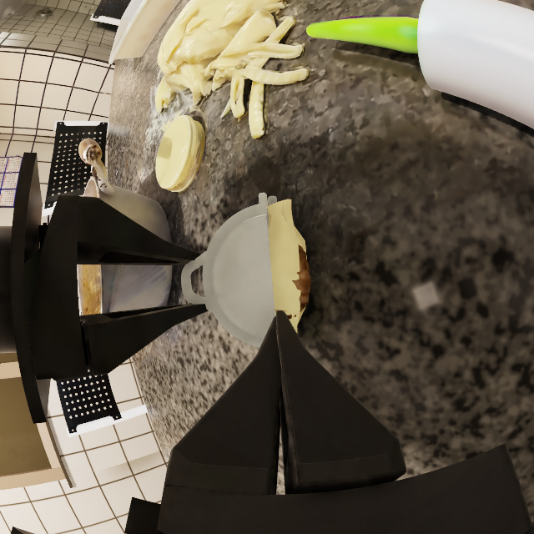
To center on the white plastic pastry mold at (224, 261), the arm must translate left.
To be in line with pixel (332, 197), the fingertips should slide 1.2in right.
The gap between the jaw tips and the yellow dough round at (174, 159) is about 7.6in.
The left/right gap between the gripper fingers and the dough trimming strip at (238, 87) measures 1.2in left.
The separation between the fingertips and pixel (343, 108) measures 4.8in.
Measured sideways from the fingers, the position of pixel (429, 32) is 2.0in right.
